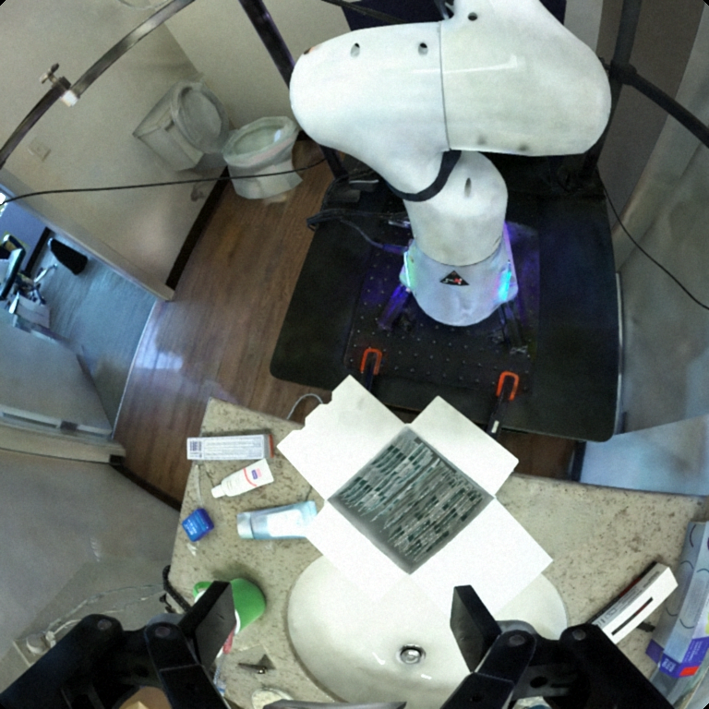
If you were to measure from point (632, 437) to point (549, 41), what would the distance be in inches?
36.67

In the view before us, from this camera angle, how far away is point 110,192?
1248 mm

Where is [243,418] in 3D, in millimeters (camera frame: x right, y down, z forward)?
(-174, 100, 510)

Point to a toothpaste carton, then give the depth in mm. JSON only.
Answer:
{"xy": [692, 532], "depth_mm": 264}

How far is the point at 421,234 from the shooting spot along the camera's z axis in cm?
34.6

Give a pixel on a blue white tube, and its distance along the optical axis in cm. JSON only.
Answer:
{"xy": [305, 511], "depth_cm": 43.8}

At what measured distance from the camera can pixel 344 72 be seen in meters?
0.178

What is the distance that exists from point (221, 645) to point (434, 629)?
554mm

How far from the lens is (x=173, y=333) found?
173.4 centimetres

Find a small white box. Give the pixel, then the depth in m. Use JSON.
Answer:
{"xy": [619, 607], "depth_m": 0.261}

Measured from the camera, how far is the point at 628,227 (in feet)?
3.020

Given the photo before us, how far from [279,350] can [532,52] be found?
571mm

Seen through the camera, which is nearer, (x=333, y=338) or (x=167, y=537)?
(x=333, y=338)

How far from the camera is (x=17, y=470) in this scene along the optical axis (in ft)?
2.709

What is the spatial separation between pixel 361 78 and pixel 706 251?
40.20 inches

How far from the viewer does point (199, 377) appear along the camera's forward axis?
1.594 metres

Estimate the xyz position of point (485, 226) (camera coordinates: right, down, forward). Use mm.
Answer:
(127, -124, 301)

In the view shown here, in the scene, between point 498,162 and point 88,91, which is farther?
point 88,91

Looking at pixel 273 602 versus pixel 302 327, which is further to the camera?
pixel 302 327

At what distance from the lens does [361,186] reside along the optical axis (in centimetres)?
66.1
